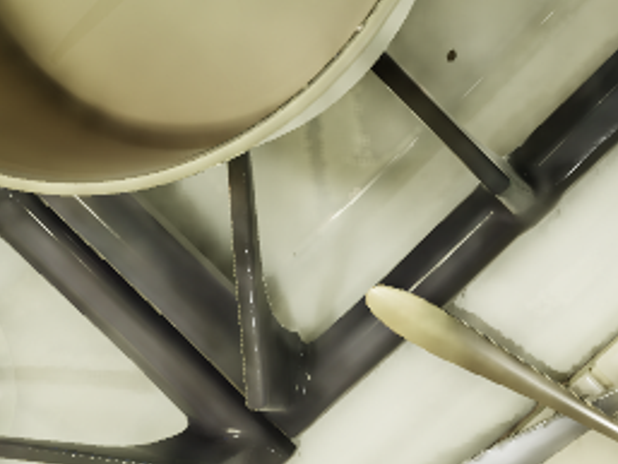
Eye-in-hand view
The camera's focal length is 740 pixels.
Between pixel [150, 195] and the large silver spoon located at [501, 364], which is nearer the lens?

The large silver spoon located at [501, 364].

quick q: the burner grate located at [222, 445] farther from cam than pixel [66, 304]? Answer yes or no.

No.

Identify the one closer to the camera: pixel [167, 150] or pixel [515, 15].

Pixel [167, 150].

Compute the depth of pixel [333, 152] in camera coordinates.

10.5 in.

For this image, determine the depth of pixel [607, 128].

8.3 in.

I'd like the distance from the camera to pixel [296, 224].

10.9 in.

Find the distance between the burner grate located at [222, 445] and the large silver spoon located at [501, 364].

3.8 in.

